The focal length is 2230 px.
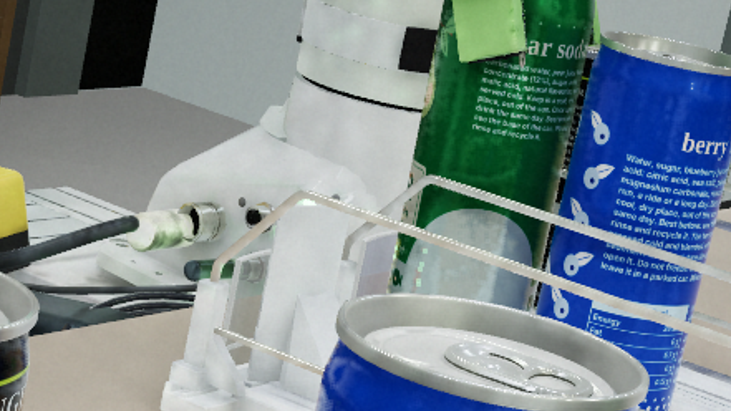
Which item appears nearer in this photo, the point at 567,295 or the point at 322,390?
the point at 322,390

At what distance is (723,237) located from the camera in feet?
3.871

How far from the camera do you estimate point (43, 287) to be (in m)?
1.278

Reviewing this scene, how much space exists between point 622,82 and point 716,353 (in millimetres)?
243

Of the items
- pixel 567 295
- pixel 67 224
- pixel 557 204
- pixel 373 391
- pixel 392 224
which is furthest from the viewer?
pixel 67 224

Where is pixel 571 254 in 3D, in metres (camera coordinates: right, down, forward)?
(0.069, 0.016, 0.742)

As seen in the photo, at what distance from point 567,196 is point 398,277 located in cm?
7.1

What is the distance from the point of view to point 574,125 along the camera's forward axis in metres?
0.823

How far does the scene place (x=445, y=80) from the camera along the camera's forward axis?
0.762 meters

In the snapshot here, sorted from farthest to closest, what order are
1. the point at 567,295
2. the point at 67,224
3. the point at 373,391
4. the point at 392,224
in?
the point at 67,224 → the point at 567,295 → the point at 392,224 → the point at 373,391

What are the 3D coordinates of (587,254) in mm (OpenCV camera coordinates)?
(74, 16, 737)

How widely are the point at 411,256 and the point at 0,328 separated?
0.410m

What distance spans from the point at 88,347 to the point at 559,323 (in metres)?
0.410

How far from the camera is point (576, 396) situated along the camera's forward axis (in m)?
0.351

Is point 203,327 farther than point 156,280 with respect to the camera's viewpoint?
No

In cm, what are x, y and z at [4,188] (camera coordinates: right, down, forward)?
(-20.9, -1.0, 129.5)

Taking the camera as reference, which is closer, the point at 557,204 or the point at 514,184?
the point at 514,184

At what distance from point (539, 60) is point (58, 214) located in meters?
0.807

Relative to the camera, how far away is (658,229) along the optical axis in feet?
2.394

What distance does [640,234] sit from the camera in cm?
73.0

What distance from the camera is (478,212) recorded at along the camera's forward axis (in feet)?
2.495

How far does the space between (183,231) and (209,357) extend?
58.0 centimetres

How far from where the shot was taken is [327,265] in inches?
29.13
